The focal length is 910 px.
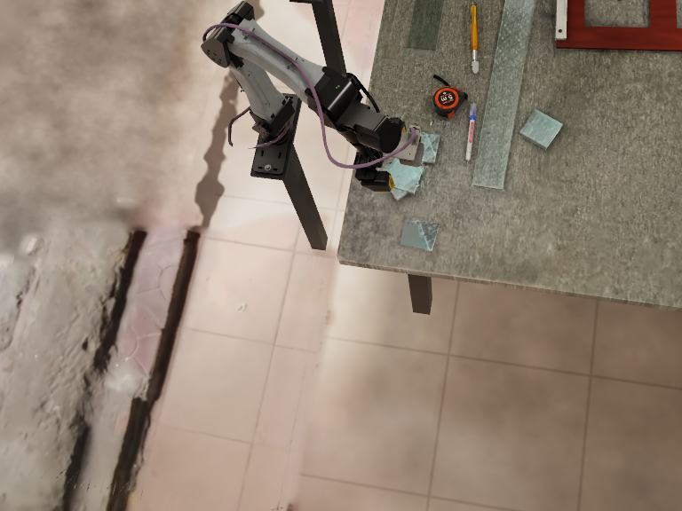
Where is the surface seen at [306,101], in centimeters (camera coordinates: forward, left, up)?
(162.4, 6.1, 27.6)

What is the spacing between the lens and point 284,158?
79.56 inches

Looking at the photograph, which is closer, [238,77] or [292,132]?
[238,77]

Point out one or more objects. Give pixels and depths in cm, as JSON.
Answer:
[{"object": "glass cutter", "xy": [473, 50], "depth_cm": 205.4}, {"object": "tape measure", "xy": [443, 95], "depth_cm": 200.0}, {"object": "long patterned glass strip", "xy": [494, 153], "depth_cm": 197.6}]

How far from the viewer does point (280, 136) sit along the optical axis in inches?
78.47

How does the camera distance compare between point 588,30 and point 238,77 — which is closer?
point 238,77

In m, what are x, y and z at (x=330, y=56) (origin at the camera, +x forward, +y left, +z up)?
(2.554, 0.029, 0.561)

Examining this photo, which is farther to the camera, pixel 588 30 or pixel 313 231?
pixel 313 231

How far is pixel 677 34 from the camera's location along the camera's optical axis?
6.595 feet

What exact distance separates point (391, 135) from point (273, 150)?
47.9 centimetres

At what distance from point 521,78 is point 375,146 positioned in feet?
1.869

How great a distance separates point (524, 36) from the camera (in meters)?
2.057

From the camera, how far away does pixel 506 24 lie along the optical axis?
2.072 metres

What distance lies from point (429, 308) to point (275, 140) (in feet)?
2.665

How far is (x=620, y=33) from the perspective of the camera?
79.78 inches

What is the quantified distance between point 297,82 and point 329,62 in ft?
3.341

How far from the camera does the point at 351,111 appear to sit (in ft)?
5.360

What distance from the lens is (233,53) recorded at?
5.432 feet
